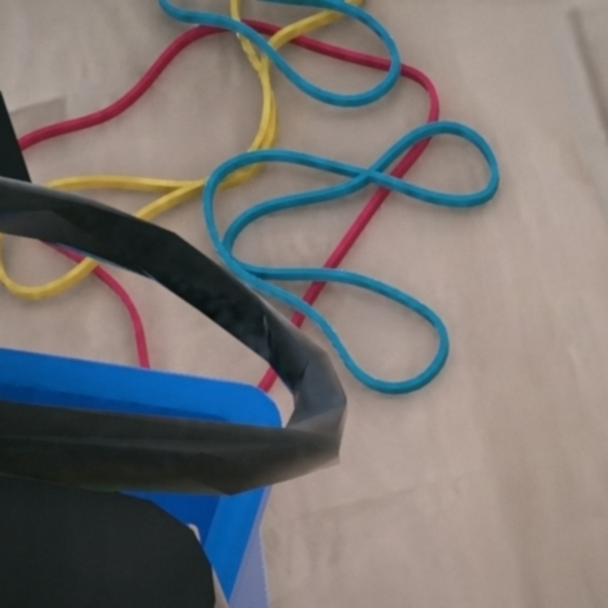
farther from lens, the yellow rubber band at <148, 211> or the spot at pixel <120, 575>: the yellow rubber band at <148, 211>
farther from lens, the spot at pixel <393, 508> or the red rubber band at <67, 124>: the red rubber band at <67, 124>
farther from lens, the spot at pixel <145, 117> or the spot at pixel <503, 511>: the spot at pixel <145, 117>
distance camera to the blue rubber band at <356, 173>: 515 mm
